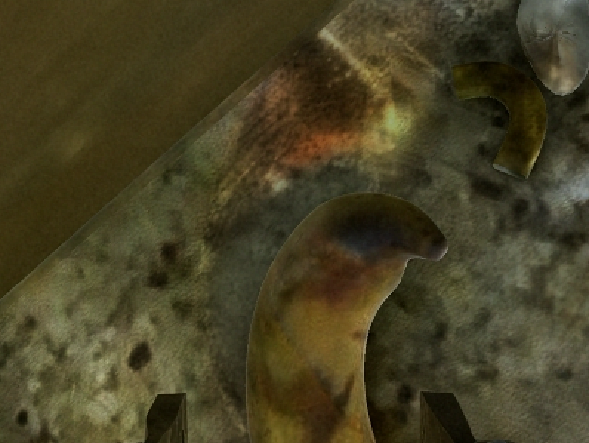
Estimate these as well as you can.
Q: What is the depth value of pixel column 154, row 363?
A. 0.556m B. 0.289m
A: B. 0.289m
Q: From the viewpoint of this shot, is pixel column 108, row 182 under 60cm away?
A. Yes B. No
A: A. Yes
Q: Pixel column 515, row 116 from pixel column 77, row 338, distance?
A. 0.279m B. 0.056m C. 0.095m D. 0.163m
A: D. 0.163m
